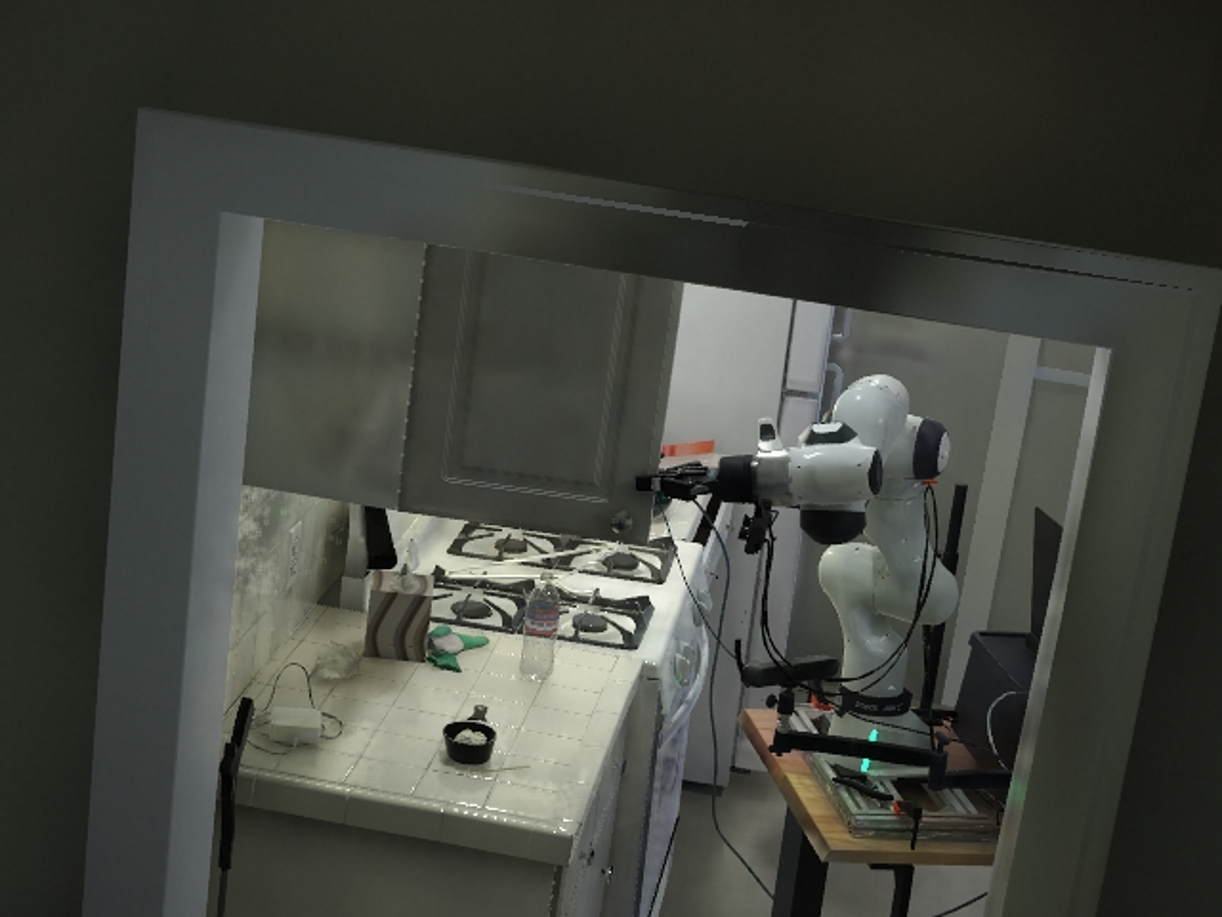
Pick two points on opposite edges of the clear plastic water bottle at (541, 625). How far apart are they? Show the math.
Real span: about 19.9 cm
Edge pixels: (535, 681), (547, 571)
Apparent span = sqrt((547 - 535)^2 + (681 - 571)^2) = 111 px
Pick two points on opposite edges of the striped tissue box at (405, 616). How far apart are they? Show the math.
Real span: about 10.8 cm
Edge pixels: (368, 612), (429, 619)
Apparent span = sqrt((429 - 368)^2 + (619 - 612)^2) = 61 px
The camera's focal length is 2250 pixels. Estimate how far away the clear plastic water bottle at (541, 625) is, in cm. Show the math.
Depth = focal length * real span / apparent span = 2250 * 19.9 / 111 = 403.4 cm
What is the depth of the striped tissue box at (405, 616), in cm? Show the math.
Depth = focal length * real span / apparent span = 2250 * 10.8 / 61 = 398.4 cm
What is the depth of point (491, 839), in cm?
345.6
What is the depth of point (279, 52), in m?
2.061
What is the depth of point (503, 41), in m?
2.029
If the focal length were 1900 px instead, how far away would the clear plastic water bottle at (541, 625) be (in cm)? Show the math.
Depth = focal length * real span / apparent span = 1900 * 19.9 / 111 = 340.6 cm
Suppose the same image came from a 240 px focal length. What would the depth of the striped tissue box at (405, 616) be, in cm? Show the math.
Depth = focal length * real span / apparent span = 240 * 10.8 / 61 = 42.5 cm
